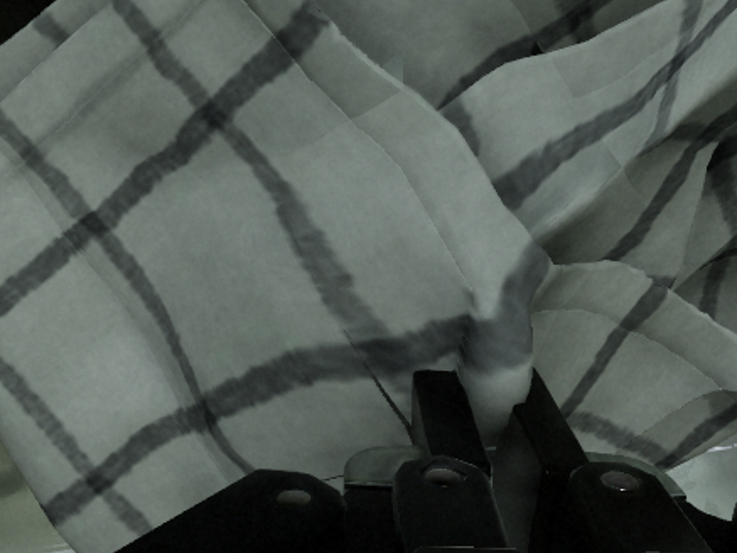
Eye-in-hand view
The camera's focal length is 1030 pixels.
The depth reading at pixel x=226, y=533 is 10.8cm.
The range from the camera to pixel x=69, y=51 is 17.9cm.
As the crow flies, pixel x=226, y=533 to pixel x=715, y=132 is 11.4cm.
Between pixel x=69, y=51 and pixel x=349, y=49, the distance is 5.5cm.
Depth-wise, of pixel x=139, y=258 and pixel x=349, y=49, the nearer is pixel x=349, y=49.
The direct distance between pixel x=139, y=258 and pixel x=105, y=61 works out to 3.6cm.
